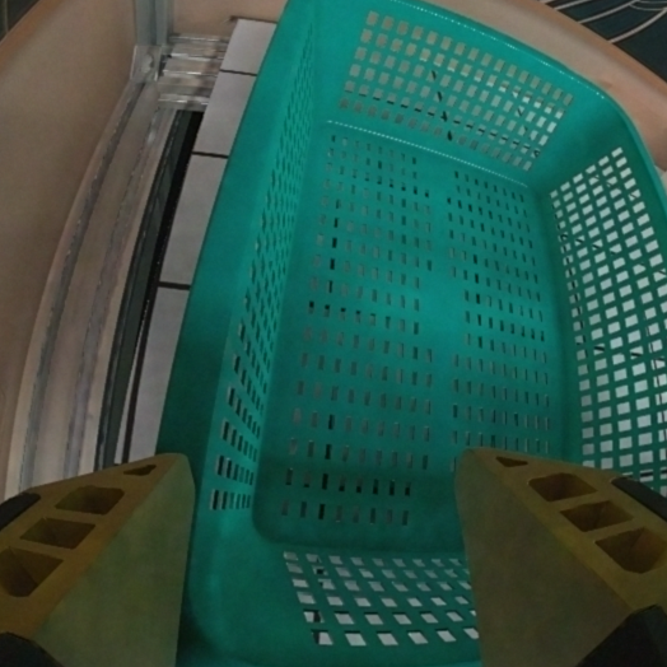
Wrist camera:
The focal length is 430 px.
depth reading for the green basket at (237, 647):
8.9 cm
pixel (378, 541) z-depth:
20.1 cm
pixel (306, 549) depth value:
18.4 cm
